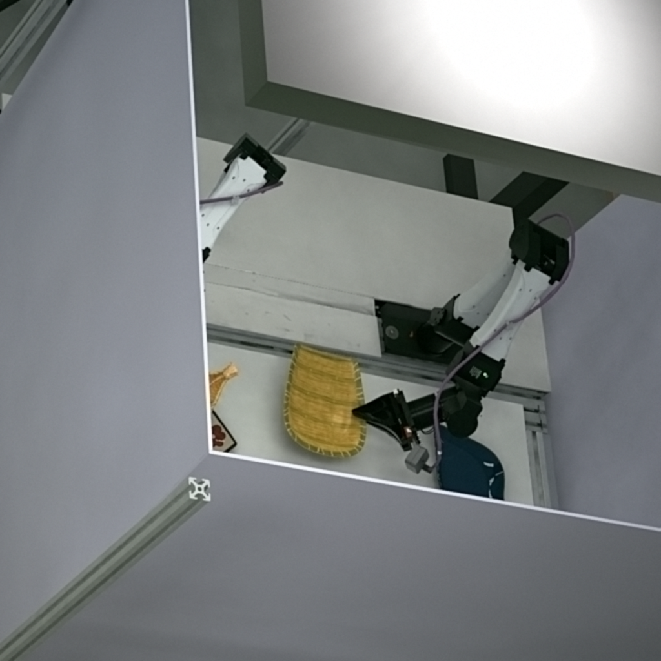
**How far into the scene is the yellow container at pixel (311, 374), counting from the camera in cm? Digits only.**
443

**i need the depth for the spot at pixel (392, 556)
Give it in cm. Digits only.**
354

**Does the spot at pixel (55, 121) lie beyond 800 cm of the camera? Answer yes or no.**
no

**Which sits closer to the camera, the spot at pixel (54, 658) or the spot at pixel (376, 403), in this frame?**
spot at pixel (54, 658)

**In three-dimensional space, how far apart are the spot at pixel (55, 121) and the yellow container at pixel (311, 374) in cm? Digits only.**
74

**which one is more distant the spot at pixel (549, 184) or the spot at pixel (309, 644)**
spot at pixel (549, 184)

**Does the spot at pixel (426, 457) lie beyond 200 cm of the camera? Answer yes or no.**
yes

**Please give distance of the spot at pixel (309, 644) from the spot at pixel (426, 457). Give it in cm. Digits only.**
63

